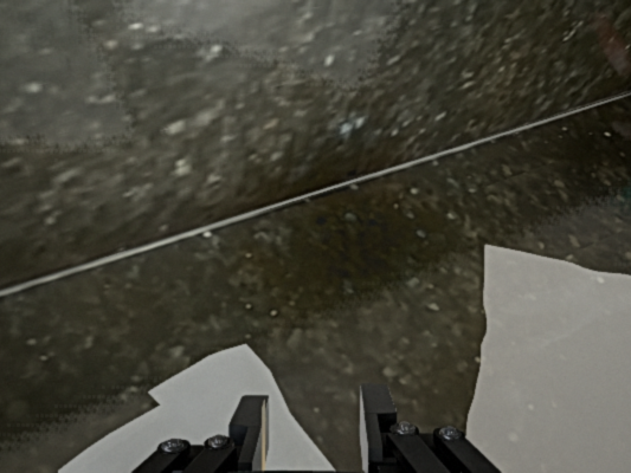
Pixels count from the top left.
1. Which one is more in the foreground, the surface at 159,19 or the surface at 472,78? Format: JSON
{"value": "surface at 159,19"}
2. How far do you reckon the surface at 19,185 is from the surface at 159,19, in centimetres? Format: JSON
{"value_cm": 11.9}
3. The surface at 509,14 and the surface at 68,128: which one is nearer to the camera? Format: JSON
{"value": "surface at 68,128"}
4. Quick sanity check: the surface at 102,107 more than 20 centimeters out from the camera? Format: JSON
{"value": true}
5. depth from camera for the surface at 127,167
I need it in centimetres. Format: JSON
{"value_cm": 37.2}
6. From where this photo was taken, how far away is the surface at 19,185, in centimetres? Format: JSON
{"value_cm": 34.2}
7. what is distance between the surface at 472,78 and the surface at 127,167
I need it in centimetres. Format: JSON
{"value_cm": 27.1}
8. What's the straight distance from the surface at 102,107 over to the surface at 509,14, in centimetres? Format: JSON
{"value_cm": 29.1}
